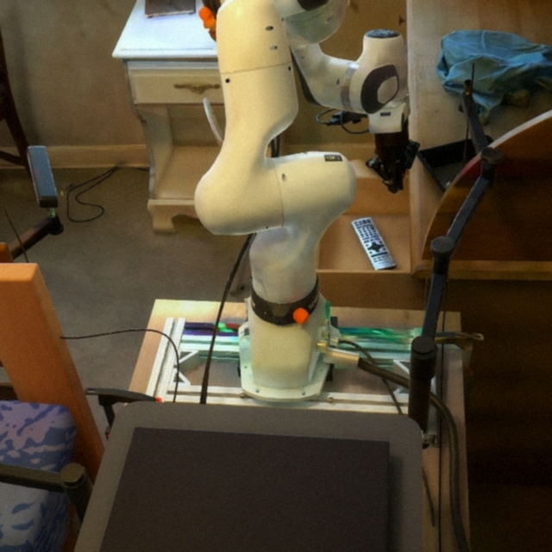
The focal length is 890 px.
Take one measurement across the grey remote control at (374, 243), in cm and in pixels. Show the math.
Physical size ≈ 5.3 cm
Edges: (364, 249), (383, 239)
Size in pixels = sqrt((383 - 364)^2 + (249 - 239)^2) = 21 px
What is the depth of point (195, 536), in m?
1.134
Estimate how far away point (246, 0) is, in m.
1.293
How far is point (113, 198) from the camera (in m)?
3.275
